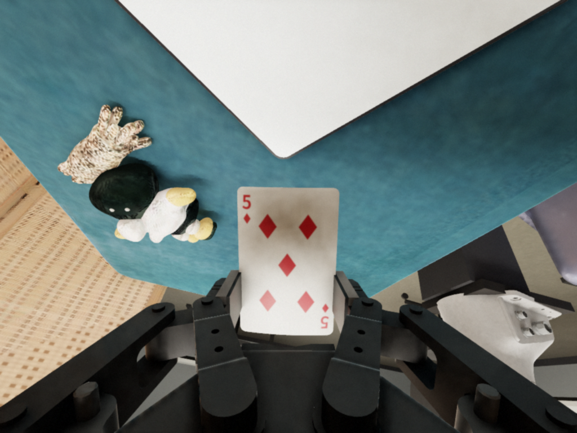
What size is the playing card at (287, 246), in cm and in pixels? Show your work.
Real size ≈ 8.6 cm
Edges: (286, 334), (288, 187)
Size in pixels = √((288 - 286)² + (334 - 187)²) = 147 px
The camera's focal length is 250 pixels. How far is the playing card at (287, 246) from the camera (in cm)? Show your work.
Depth = focal length × real size / size in pixels = 250 × 8.6 / 147 = 14.6 cm
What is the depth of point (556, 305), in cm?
48.9
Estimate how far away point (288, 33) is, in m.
0.201
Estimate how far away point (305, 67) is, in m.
0.219
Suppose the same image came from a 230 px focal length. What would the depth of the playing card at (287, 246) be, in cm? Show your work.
Depth = focal length × real size / size in pixels = 230 × 8.6 / 147 = 13.5 cm
